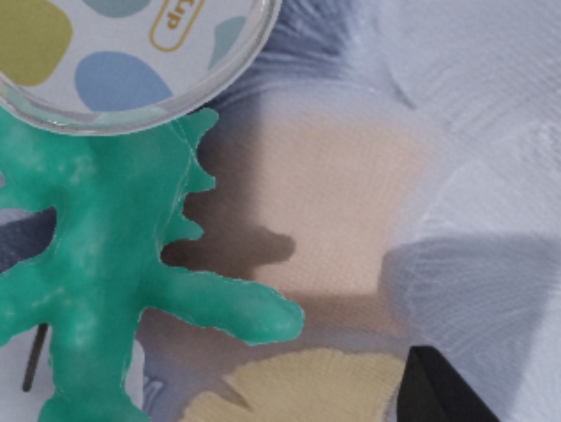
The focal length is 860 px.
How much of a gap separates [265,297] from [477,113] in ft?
0.136

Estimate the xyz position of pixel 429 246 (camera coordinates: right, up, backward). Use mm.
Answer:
(24, -6, -143)

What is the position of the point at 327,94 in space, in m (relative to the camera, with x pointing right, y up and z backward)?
(0.006, 0.017, -0.124)

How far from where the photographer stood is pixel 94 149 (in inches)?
4.39

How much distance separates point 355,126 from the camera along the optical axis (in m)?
0.128

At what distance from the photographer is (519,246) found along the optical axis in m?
0.144

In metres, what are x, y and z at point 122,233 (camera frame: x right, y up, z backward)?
(-0.021, -0.003, -0.112)

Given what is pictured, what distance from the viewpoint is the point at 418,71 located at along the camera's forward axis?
0.404 feet

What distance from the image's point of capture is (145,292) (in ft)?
0.381

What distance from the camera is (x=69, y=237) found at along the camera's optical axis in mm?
112

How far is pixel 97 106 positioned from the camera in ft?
0.337

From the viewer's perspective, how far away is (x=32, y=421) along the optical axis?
12.5 centimetres

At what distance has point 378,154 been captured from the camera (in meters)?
0.132
